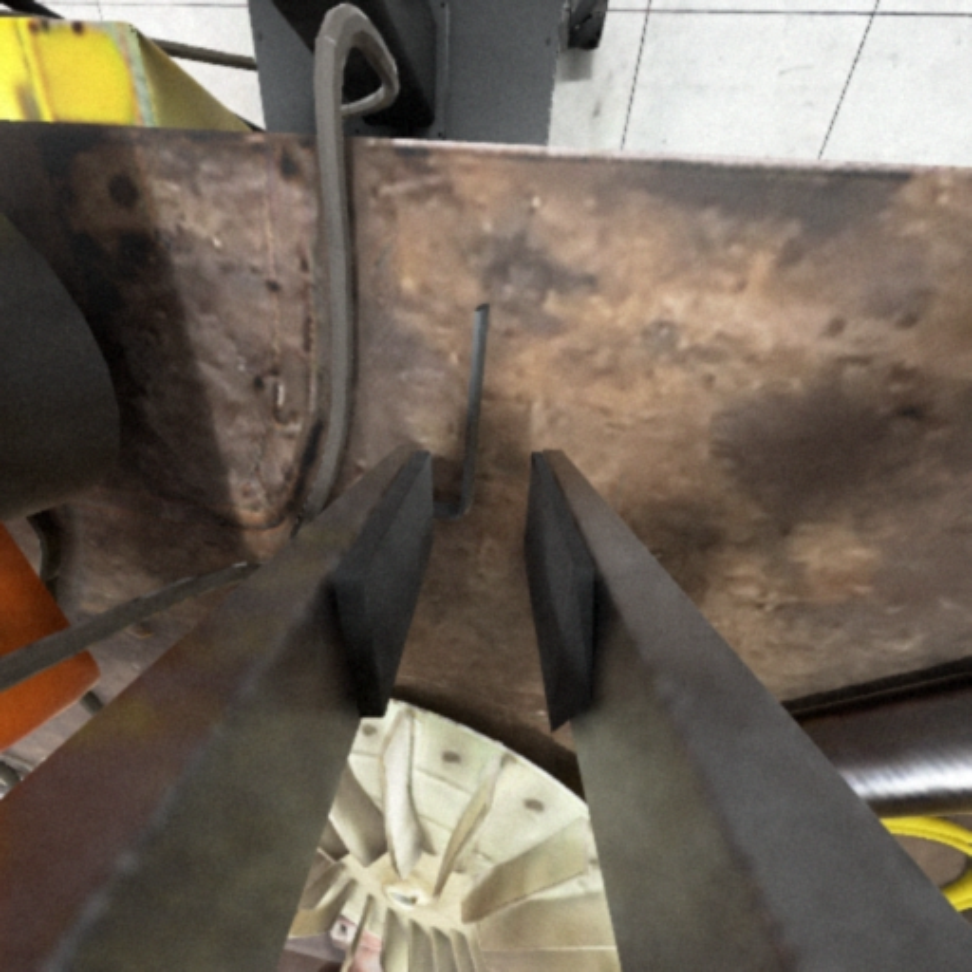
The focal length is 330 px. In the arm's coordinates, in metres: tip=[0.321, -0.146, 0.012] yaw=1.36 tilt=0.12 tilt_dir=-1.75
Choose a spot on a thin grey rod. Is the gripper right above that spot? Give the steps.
Thin grey rod: at (483, 314)
Going straight down, the gripper lands at: (496, 446)
Error right in the image ≈ -0.005 m
Error up in the image ≈ 0.039 m
Image right, in the arm's axes = (cos(yaw), sin(yaw)) = (cos(1.36), sin(1.36)) = (0.209, 0.978)
Image up, in the arm's axes = (-sin(yaw), cos(yaw)) = (-0.978, 0.209)
Move = error right × image right + error up × image up = -0.005 × (0.209, 0.978) + 0.039 × (-0.978, 0.209) = (-0.039, 0.003) m
New position = tip + move = (0.321, -0.146) + (-0.039, 0.003) = (0.282, -0.143) m
Distance to move = √((-0.039)² + 0.003²) = 0.039 m
Lined up (within 0.02 m)? 0.039 ≥ 0.02, so no
